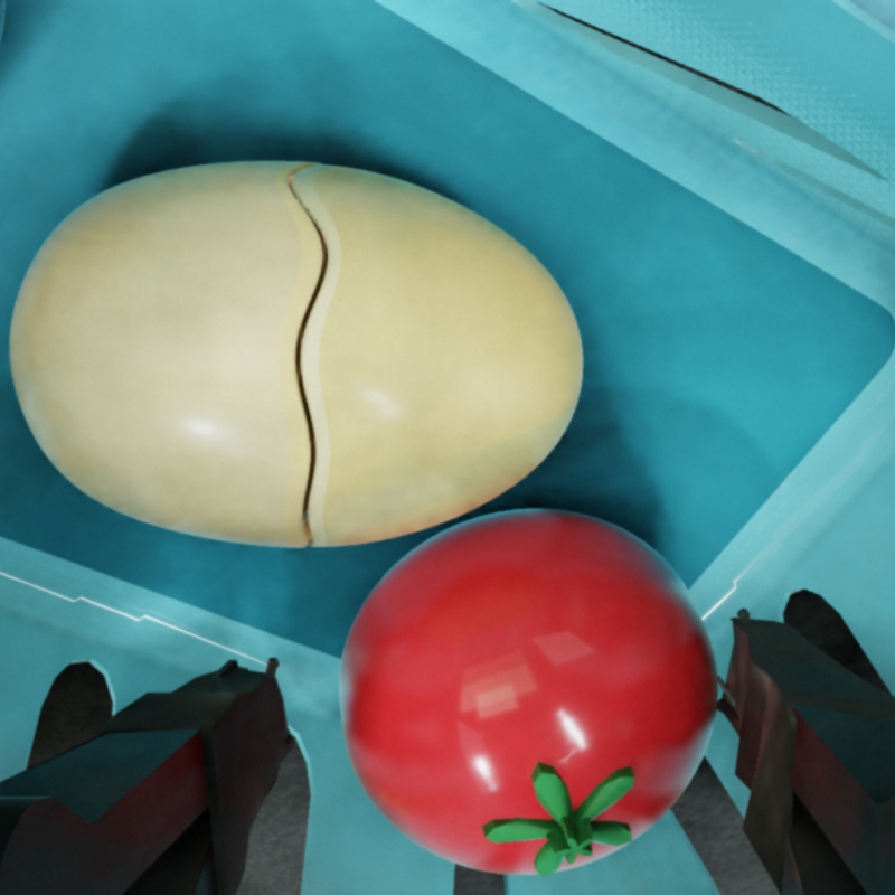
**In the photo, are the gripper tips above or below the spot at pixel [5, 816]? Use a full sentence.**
The gripper tips appear above the spot at pixel [5, 816] in the photo.

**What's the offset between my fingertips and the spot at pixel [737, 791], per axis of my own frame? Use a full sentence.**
Reaching the spot at pixel [737, 791] means the fingers travel 35 mm to the right, 23 mm down and 12 mm forward.

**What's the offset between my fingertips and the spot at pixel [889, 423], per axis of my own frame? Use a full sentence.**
Reaching the spot at pixel [889, 423] means the fingers travel 56 mm to the right, 32 mm up and 21 mm forward.

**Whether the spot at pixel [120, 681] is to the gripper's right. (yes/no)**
no

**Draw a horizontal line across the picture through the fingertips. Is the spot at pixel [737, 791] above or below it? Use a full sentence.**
The spot at pixel [737, 791] appears below the fingertips in the picture.

